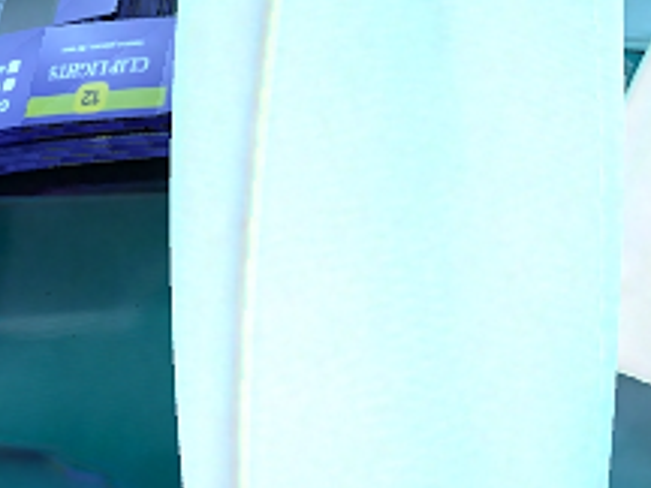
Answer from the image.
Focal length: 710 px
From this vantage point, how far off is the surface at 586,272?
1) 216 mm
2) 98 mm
2
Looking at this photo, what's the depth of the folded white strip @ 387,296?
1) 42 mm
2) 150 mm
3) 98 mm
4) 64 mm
3
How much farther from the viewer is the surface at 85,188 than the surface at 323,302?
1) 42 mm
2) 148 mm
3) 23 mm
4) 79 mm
2
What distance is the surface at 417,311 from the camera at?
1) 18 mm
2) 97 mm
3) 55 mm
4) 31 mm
2
